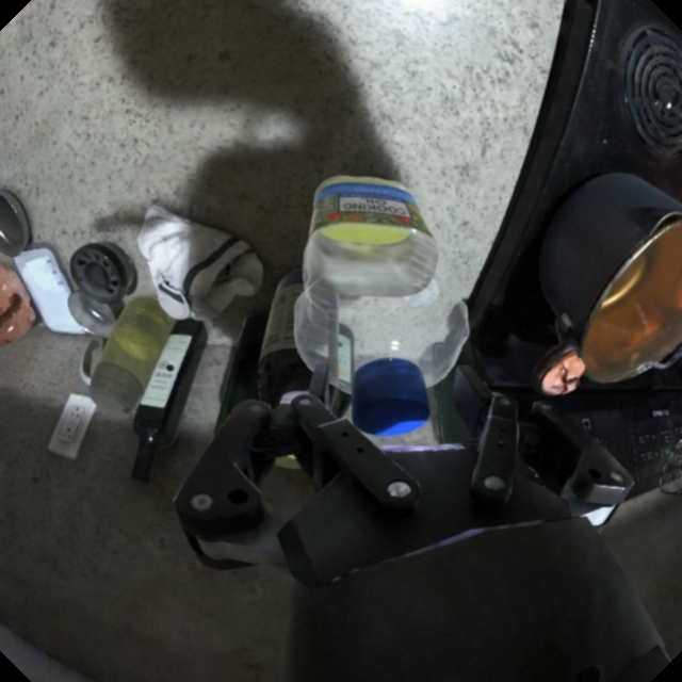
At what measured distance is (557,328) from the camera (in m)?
0.291

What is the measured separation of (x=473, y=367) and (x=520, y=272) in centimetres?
14.6

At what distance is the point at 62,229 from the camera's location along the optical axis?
1.119 feet

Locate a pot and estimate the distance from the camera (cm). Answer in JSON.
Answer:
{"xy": [602, 232], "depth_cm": 21.2}

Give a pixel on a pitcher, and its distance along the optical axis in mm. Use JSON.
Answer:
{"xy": [147, 343], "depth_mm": 411}

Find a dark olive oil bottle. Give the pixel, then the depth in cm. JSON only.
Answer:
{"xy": [182, 339], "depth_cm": 45.2}

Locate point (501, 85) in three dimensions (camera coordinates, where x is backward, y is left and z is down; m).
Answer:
(-0.229, -0.170, -0.270)

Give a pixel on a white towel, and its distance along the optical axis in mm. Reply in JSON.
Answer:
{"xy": [189, 260], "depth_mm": 343}

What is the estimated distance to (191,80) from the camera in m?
0.228

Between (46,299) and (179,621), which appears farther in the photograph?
(46,299)

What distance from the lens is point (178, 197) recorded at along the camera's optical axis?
1.093ft

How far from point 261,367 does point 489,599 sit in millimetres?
311

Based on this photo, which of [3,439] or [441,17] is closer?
[441,17]

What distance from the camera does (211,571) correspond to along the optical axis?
29.6cm

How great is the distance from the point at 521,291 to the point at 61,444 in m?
0.730

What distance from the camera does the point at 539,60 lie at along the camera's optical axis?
195 millimetres

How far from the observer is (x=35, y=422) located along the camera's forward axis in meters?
0.359

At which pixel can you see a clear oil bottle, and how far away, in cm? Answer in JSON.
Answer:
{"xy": [385, 260], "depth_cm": 20.8}

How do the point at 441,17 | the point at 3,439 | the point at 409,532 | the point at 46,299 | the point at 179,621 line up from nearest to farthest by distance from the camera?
the point at 409,532
the point at 441,17
the point at 179,621
the point at 3,439
the point at 46,299

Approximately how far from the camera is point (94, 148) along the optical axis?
26.4 cm

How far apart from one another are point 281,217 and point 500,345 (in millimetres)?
356

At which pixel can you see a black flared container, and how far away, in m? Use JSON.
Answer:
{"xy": [114, 266], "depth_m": 0.337}

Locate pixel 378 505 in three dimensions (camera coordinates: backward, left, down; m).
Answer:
(-0.070, -0.009, 0.040)
